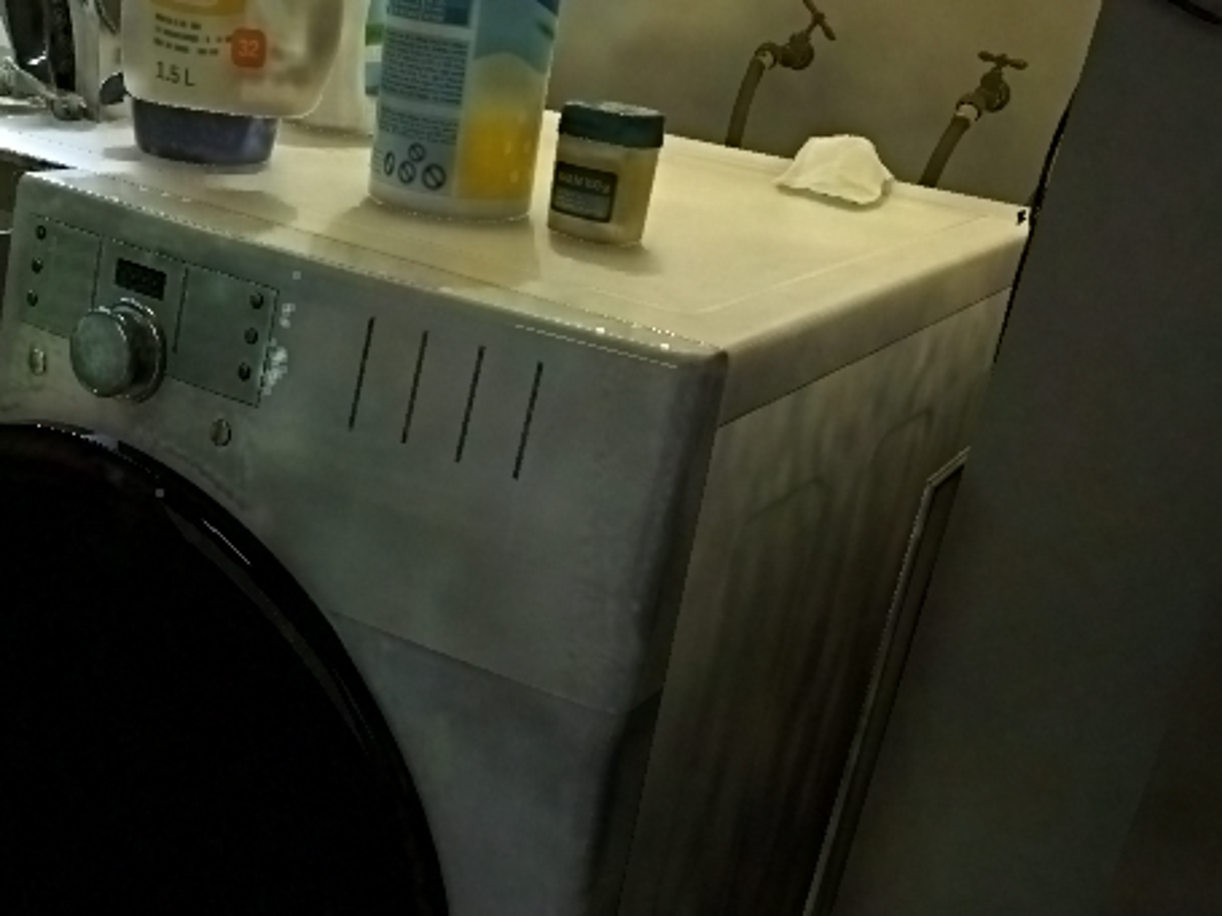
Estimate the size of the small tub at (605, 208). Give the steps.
True span ≈ 6.0 cm
Edges: (593, 243), (608, 142)
Span in the image = sqrt((608 - 593)^2 + (243 - 142)^2) = 102 px
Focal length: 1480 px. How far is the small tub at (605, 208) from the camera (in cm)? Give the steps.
Depth = focal length * true span / span in the image = 1480 * 6.0 / 102 = 87.1 cm
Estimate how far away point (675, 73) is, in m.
1.640
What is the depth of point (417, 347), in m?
0.760
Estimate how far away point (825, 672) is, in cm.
104.6
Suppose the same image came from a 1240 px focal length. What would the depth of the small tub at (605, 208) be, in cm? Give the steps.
Depth = focal length * true span / span in the image = 1240 * 6.0 / 102 = 72.9 cm
